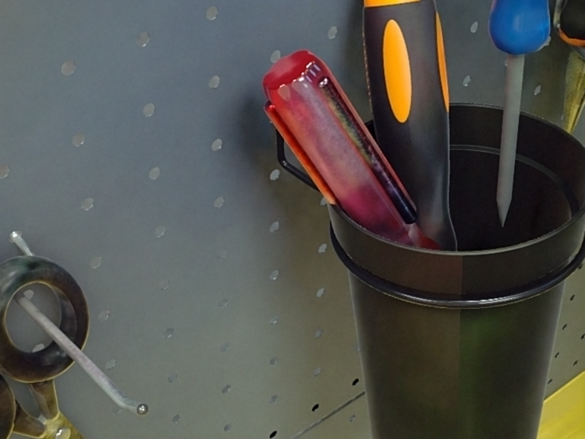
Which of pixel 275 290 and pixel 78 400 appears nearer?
pixel 78 400

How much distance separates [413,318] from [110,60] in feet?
0.40

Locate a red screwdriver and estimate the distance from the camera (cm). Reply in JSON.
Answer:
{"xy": [309, 113], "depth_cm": 30.6}

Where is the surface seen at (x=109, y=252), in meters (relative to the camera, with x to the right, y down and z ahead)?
(-0.060, 0.011, 0.352)

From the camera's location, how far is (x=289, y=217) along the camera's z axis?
0.41 meters

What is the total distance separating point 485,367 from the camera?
0.34 metres

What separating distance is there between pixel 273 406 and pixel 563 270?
18.6 centimetres

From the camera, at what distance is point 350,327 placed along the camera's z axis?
47.9cm

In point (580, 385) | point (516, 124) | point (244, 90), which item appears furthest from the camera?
point (580, 385)

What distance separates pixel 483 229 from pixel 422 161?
0.177 ft

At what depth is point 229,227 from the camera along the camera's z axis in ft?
1.27

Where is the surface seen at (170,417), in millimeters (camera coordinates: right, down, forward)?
(-49, 79, 425)

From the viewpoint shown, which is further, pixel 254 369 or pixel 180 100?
pixel 254 369

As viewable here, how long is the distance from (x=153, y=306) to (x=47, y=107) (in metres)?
0.10

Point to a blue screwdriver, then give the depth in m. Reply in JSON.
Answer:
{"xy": [513, 31], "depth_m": 0.302}

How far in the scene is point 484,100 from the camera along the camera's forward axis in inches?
17.82

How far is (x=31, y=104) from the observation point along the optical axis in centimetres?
30.0

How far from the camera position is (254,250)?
0.40 m

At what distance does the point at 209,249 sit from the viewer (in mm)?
386
